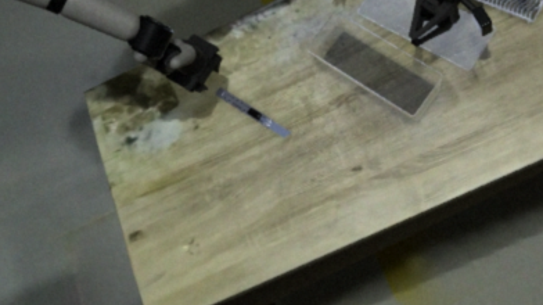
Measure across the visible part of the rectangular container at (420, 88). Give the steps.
Physical size: about 11.1 cm
Opposite edges: (362, 87), (389, 43)
Size in pixels = sqrt((389 - 362)^2 + (87 - 43)^2) = 52 px
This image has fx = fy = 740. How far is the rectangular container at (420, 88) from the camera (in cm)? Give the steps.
Distance from the camera = focal length * physical size / size in pixels = 740 * 11.1 / 52 = 158.0 cm
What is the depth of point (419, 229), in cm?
185.2
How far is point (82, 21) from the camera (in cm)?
122.8
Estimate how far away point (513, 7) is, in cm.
151.2
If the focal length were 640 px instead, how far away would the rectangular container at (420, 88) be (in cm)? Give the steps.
Distance from the camera = focal length * physical size / size in pixels = 640 * 11.1 / 52 = 136.6 cm
